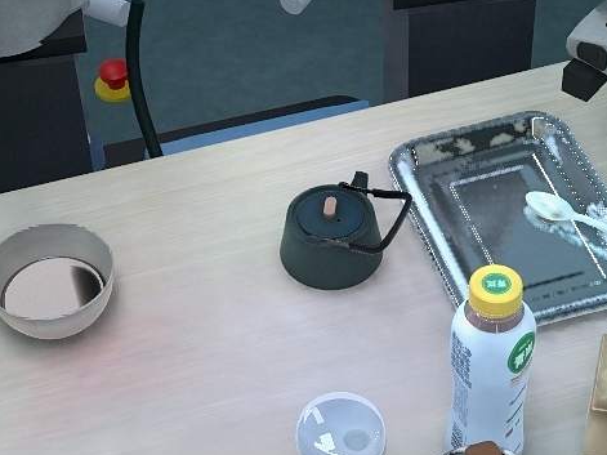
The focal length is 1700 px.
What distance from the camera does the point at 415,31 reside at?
184.6 centimetres

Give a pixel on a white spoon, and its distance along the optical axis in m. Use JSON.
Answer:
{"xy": [536, 200], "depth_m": 1.622}

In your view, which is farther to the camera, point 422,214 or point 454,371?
point 422,214

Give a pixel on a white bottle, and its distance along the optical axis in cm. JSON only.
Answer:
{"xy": [478, 353], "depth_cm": 129.6}

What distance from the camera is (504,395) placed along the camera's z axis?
4.353 feet

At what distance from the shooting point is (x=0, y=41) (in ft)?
5.794

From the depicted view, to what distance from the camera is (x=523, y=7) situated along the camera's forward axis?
184.7 cm

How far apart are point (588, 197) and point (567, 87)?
0.215 m

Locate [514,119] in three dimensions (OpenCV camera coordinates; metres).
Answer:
(0.208, -0.107, 1.681)

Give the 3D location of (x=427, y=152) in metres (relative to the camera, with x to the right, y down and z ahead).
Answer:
(0.121, -0.073, 1.665)

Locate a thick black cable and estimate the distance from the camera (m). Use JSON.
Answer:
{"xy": [138, 98], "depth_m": 1.843}

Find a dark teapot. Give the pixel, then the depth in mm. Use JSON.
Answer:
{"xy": [324, 255], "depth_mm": 1534}

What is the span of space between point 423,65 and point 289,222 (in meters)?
0.403

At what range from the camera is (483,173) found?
1658 millimetres

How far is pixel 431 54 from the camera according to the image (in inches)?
73.79

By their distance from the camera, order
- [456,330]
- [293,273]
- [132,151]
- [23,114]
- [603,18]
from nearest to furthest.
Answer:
[456,330]
[603,18]
[293,273]
[23,114]
[132,151]

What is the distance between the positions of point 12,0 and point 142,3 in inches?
5.73

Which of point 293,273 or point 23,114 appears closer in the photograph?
point 293,273

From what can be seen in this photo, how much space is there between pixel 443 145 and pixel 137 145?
36.99 inches

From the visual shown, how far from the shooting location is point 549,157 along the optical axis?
5.470ft

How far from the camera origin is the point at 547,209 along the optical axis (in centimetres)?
161.8
